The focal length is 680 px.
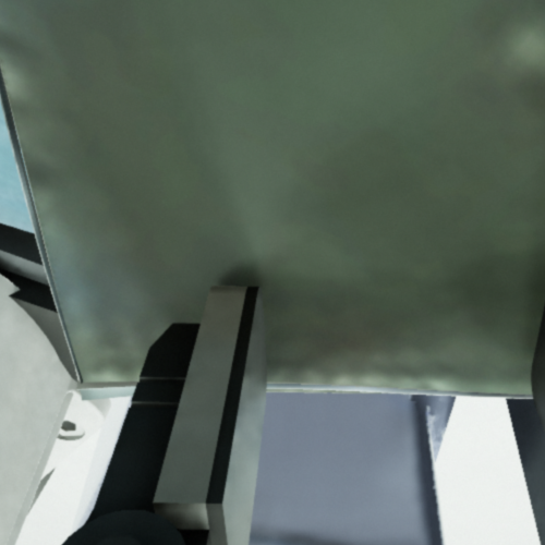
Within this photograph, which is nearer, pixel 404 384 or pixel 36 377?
pixel 404 384

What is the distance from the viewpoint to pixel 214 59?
3.00 inches

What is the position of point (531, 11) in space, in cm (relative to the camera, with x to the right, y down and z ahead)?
(2.8, -2.8, 7.0)

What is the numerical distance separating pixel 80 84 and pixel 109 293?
33mm

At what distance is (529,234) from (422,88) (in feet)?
0.089

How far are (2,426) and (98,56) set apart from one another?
21.7 centimetres

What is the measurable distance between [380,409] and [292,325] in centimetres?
42.5

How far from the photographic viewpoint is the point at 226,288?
3.71 inches

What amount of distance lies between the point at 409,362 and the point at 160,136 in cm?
5.3

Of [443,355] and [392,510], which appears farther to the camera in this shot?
[392,510]

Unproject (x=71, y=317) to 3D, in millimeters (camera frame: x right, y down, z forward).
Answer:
(-30, 7, 105)

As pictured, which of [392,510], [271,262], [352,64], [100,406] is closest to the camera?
[352,64]

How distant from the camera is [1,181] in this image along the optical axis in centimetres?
24.3

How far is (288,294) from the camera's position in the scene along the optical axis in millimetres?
100

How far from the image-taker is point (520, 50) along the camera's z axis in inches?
2.87

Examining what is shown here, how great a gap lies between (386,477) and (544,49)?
0.434m

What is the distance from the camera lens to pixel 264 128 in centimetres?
8.2

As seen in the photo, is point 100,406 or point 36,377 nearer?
point 36,377

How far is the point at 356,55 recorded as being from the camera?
0.075 m

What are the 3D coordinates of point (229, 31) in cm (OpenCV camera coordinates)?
(-0.5, -2.7, 7.4)

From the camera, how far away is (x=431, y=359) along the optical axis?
107mm

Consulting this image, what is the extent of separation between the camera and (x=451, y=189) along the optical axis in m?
0.086

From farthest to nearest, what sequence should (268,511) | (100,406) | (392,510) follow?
(392,510)
(268,511)
(100,406)
